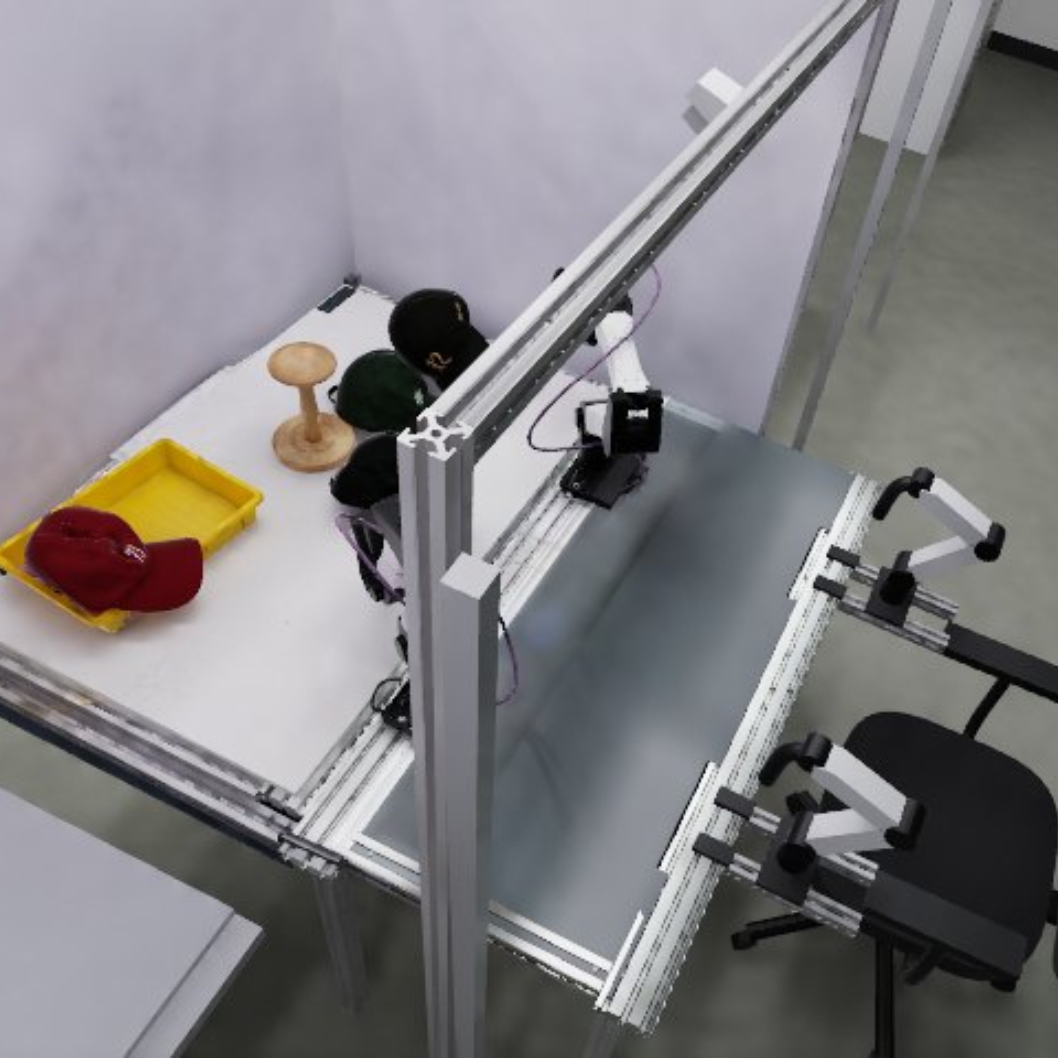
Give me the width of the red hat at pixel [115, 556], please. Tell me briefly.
Somewhere near 0.16 m.
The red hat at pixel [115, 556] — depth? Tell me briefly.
It's about 1.64 m away.
